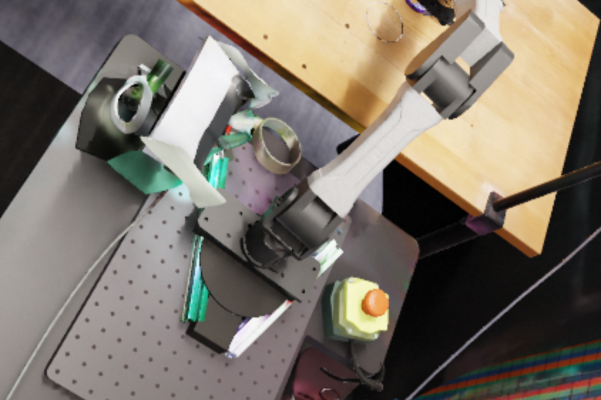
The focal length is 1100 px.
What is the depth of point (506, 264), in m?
2.331
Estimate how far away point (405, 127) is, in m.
1.487
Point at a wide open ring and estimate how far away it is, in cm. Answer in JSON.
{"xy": [258, 124], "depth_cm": 171.7}
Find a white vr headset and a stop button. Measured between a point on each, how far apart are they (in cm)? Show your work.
White vr headset: pixel (208, 93), depth: about 143.0 cm
Stop button: pixel (343, 319), depth: about 164.7 cm
Offset across the image: about 37.3 cm
Depth offset = 164.7 - 143.0 = 21.7 cm
Distance = sqrt(offset across the image^2 + depth offset^2) = sqrt(37.3^2 + 21.7^2) = 43.2 cm
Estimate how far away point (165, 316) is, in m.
1.512
